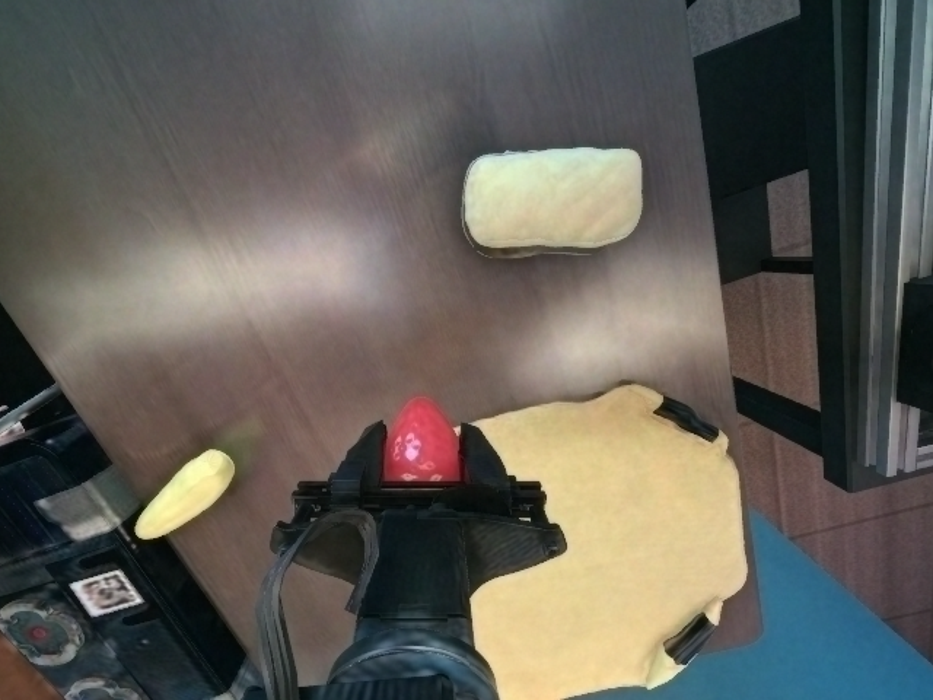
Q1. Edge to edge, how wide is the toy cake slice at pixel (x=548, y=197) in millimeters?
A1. 50 mm or so.

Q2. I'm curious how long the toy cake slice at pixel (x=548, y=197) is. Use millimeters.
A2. Around 89 mm, longest side.

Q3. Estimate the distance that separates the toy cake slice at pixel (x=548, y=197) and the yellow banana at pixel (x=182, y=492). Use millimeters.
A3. Estimated: 283 mm.

